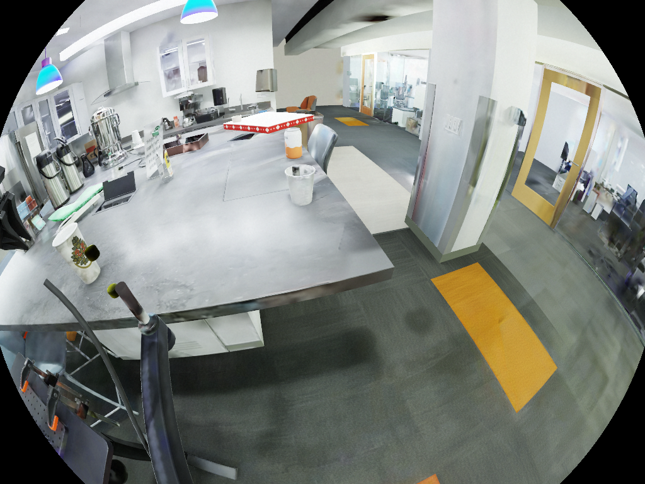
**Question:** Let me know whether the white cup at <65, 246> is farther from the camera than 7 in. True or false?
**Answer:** True

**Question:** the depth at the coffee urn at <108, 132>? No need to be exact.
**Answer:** Approximately 41 in

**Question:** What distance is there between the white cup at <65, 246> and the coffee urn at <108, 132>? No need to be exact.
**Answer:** Approximately 57 in

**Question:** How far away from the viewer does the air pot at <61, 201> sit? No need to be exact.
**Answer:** Approximately 30 in

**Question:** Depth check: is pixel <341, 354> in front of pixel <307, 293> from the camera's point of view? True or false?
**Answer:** False

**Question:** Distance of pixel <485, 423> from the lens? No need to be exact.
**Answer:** Approximately 32 in

